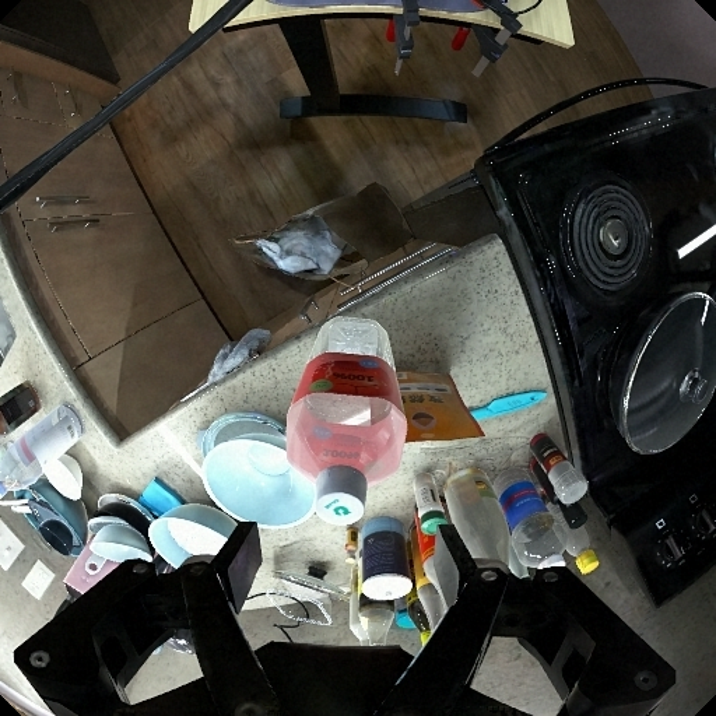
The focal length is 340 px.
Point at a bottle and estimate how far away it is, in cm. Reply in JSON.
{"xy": [330, 409], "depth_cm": 22.7}
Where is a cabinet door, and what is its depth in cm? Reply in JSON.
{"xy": [92, 285], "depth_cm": 67.6}
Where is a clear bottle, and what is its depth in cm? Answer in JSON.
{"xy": [513, 484], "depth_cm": 51.3}
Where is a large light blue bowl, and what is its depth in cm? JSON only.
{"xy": [223, 527], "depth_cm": 51.6}
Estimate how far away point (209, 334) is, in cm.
113.5
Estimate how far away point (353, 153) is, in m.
1.091
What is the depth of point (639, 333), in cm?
34.1
